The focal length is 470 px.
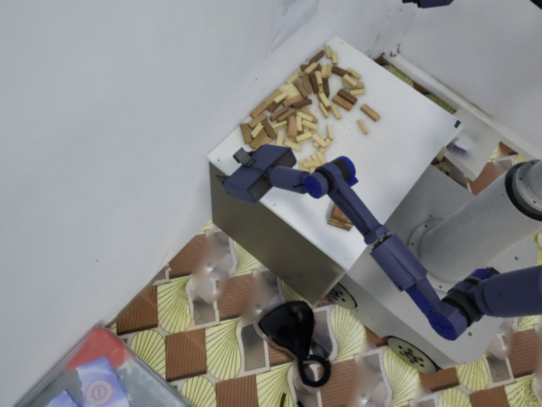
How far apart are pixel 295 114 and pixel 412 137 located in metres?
0.38

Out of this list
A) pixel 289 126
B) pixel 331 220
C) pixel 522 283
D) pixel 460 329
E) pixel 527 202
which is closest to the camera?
pixel 522 283

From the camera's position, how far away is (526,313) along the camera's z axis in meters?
0.73

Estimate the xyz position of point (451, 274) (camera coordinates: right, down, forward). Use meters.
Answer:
(0.561, 0.219, 1.464)

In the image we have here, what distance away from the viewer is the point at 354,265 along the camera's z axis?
1.52 m

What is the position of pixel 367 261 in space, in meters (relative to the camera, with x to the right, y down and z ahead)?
(0.314, 0.189, 1.532)

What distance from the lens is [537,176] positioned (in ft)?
3.43

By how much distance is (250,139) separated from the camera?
1.41 metres

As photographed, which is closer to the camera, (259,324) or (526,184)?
(526,184)

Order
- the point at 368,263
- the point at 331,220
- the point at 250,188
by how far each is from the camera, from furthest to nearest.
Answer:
the point at 368,263 > the point at 331,220 > the point at 250,188

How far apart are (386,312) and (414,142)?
1.799ft

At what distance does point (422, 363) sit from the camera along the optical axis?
1.61 metres

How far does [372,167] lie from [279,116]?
0.33 metres

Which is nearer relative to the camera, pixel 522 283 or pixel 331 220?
pixel 522 283

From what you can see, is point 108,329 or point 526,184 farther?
point 108,329

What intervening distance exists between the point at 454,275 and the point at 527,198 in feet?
1.52

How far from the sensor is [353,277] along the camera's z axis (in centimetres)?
150.4

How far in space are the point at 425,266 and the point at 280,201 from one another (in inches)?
21.49

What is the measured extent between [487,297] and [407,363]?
3.376ft

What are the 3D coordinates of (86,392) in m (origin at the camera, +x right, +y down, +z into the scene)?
(-0.571, 0.583, 1.455)

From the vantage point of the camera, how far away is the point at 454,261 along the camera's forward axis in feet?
4.58

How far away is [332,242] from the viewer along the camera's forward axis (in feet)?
4.33

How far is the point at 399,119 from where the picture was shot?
1.52 metres
